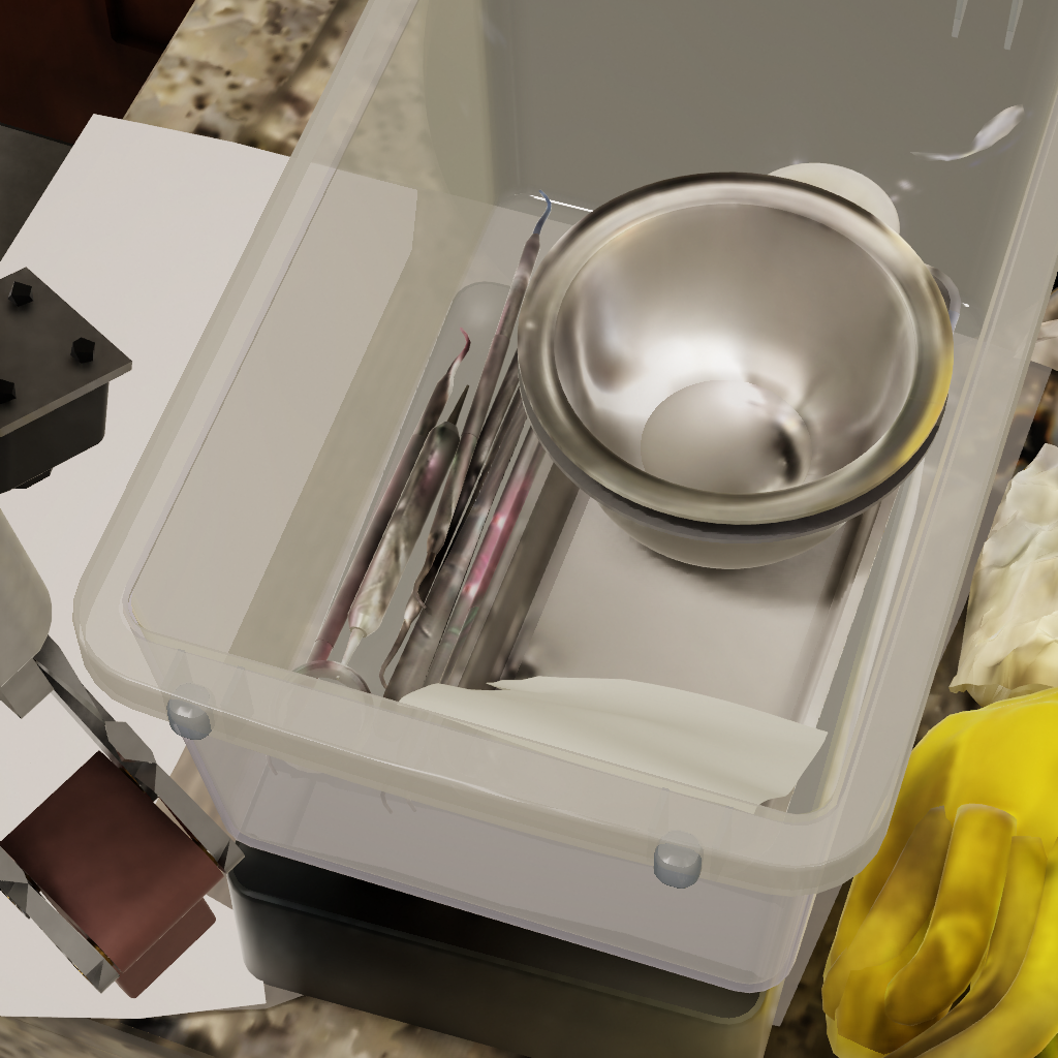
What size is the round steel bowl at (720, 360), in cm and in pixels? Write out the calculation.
Real size ≈ 11.1 cm
Edge pixels: (517, 348), (953, 348)
Size in the image = 953 - 517 = 436 px
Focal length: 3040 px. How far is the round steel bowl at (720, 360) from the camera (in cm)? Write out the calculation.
Depth = focal length · real size / size in the image = 3040 · 11.1 / 436 = 77.4 cm
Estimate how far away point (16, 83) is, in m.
1.932
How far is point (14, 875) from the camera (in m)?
0.471
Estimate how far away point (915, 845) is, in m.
0.753
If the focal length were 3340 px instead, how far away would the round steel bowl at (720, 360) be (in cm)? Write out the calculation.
Depth = focal length · real size / size in the image = 3340 · 11.1 / 436 = 85.0 cm
